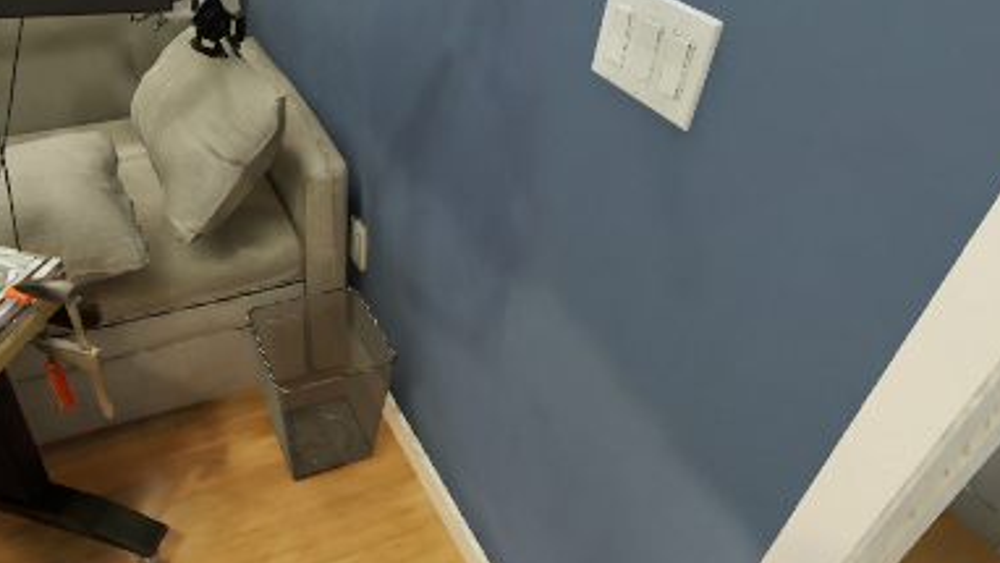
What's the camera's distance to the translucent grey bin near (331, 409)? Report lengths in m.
1.58 metres.
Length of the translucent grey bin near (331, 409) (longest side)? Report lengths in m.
0.41 metres.
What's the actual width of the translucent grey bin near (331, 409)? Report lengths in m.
0.28 metres.
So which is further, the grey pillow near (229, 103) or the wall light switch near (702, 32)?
The grey pillow.
